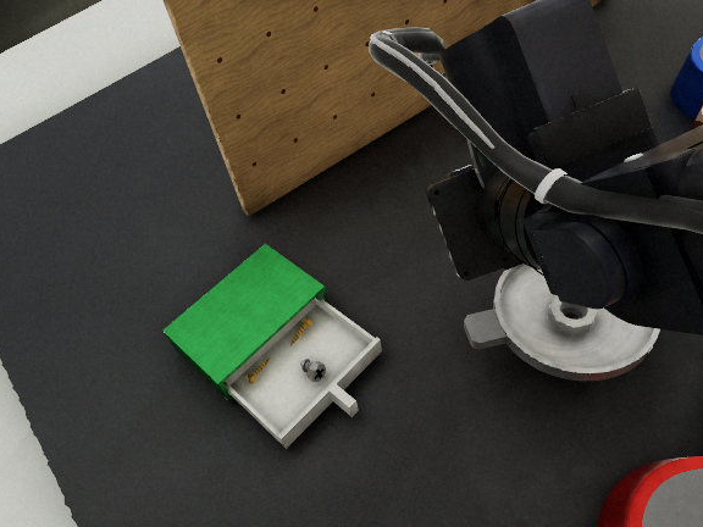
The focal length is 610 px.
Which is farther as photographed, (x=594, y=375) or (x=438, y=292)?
(x=438, y=292)

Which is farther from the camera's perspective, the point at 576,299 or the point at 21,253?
the point at 21,253

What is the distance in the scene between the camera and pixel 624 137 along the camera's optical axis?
0.857ft

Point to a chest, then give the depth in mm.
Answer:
(265, 329), 511 mm

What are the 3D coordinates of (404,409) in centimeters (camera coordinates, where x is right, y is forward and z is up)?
(4.2, 49.2, -11.7)

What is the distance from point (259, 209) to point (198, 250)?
7.8 centimetres

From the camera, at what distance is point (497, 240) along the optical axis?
0.358 metres

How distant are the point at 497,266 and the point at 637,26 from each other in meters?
0.530

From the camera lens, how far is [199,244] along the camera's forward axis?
630 millimetres

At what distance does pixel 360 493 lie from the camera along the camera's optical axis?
455 millimetres

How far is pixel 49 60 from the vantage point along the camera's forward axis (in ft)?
3.091

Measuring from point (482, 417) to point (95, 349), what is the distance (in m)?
0.356

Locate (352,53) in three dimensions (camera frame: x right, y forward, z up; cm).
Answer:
(0.0, 59.5, 20.5)

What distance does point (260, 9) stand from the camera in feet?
1.656

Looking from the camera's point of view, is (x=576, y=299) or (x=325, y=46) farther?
(x=325, y=46)

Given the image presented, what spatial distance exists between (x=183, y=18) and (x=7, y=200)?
1.295 feet

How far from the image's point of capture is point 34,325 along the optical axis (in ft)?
1.938

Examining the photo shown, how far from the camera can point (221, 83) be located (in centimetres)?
52.4
